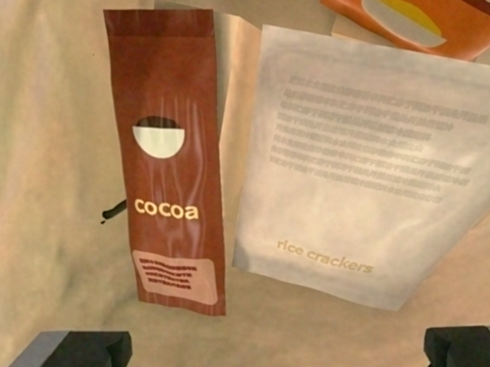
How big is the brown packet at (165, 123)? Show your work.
Physical size ≈ 12.4 cm
Edges: (158, 9), (177, 307)
Size in pixels = sqrt((177 - 158)^2 + (307 - 9)^2) = 299 px
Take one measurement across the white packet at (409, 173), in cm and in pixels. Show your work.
Physical size ≈ 10.5 cm
Edges: (385, 309), (432, 54)
Size in pixels = sqrt((432 - 385)^2 + (309 - 54)^2) = 259 px
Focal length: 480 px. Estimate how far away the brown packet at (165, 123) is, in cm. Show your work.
Distance from the camera = focal length * physical size / size in pixels = 480 * 12.4 / 299 = 19.9 cm
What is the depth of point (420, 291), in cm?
24.5
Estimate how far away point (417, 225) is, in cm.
17.1
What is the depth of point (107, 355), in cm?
7.4
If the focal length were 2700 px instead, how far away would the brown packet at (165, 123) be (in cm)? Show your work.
Distance from the camera = focal length * physical size / size in pixels = 2700 * 12.4 / 299 = 112.0 cm
